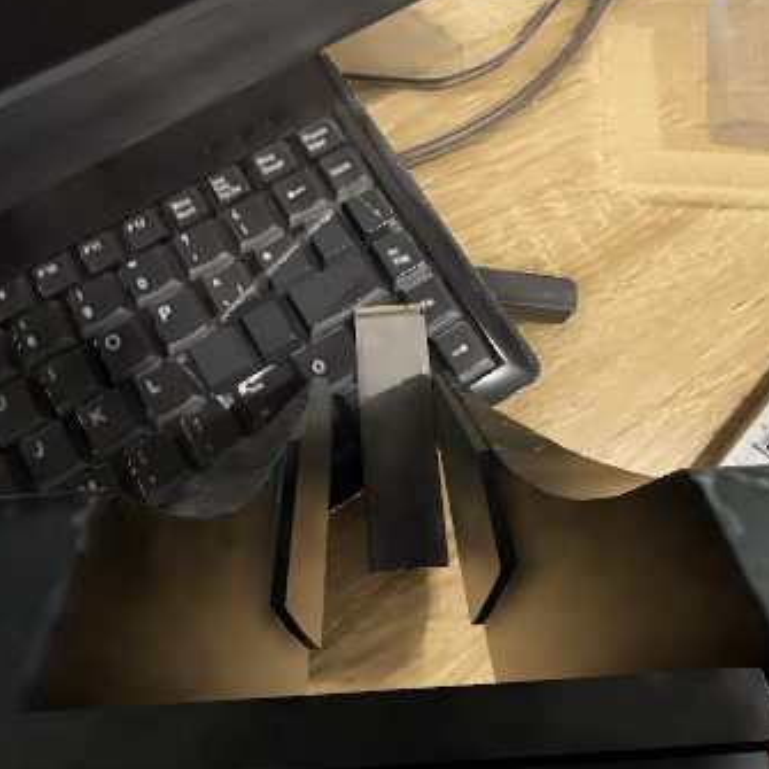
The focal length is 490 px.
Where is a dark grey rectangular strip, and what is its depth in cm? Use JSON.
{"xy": [416, 480], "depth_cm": 14.6}
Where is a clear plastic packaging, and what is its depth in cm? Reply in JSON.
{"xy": [767, 63], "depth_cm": 22.0}
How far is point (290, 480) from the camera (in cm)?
8.9
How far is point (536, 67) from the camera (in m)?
0.227
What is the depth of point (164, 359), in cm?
15.9
